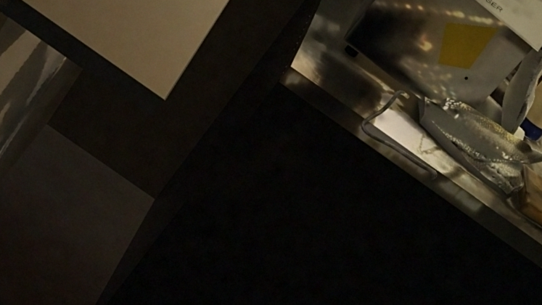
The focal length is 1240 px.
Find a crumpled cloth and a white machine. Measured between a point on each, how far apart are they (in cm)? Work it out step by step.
Crumpled cloth: at (493, 131), depth ≈ 237.6 cm
White machine: at (427, 25), depth ≈ 238.9 cm
Offset across the image ≈ 23.9 cm
Depth offset = 238.9 − 237.6 = 1.3 cm
Total distance = √(offset across the image² + depth offset²) = √(23.9² + 1.3²) = 23.9 cm
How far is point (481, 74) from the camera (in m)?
2.398
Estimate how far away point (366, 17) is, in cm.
241.7
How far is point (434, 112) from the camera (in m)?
2.423
